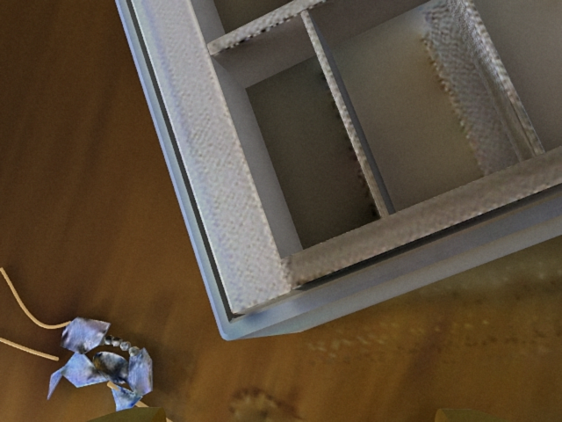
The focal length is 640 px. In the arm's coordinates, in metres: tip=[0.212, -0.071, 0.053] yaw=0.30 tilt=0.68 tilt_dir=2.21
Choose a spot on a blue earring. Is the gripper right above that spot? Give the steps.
Blue earring: at (90, 375)
Going straight down, the gripper lands at: (377, 379)
Error right in the picture ≈ -0.085 m
Error up in the picture ≈ -0.001 m
Picture right, in the arm's axes = (cos(yaw), sin(yaw)) = (cos(0.30), sin(0.30)) = (0.955, 0.296)
Picture up, in the arm's axes = (-sin(yaw), cos(yaw)) = (-0.296, 0.955)
Move = error right * picture right + error up * picture up = -0.085 * (0.955, 0.296) + (-0.001) * (-0.296, 0.955) = (-0.081, -0.026) m
New position = tip + move = (0.212, -0.071) + (-0.081, -0.026) = (0.131, -0.097) m
Length of the move = sqrt((-0.081)^2 + (-0.026)^2) = 0.085 m
Lined up (within 0.02 m)? 0.085 >= 0.02, so no
